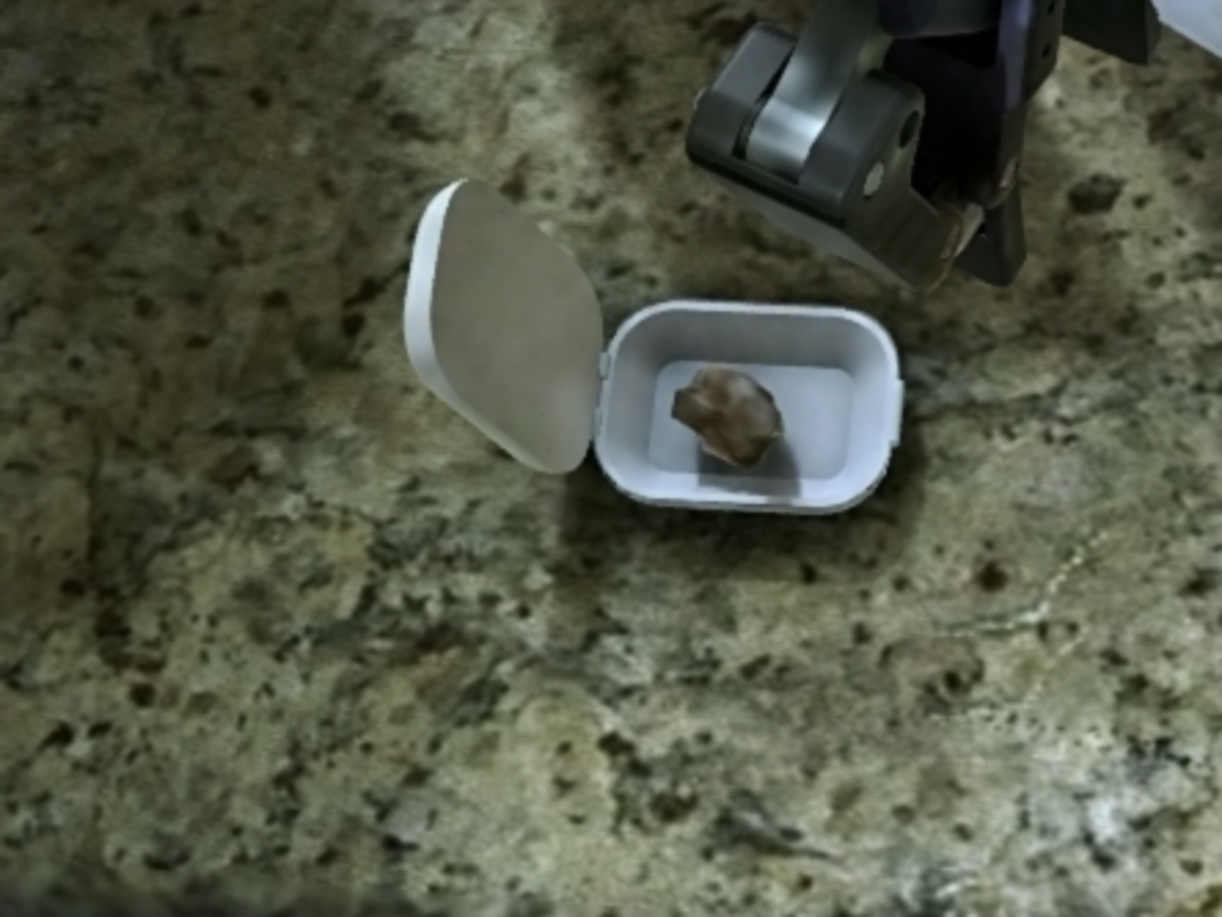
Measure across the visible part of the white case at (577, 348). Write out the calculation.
Physical size: about 10.3 cm
Opposite edges: (407, 289), (891, 456)
Size in the image = sqrt((891 - 407)^2 + (456 - 289)^2) = 512 px
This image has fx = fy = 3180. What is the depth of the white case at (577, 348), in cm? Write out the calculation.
Distance from the camera = focal length * physical size / size in the image = 3180 * 10.3 / 512 = 64.0 cm
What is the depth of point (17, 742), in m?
0.634
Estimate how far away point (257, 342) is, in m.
0.663
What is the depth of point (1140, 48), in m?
0.554
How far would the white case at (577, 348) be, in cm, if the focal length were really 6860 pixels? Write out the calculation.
Distance from the camera = focal length * physical size / size in the image = 6860 * 10.3 / 512 = 138.0 cm
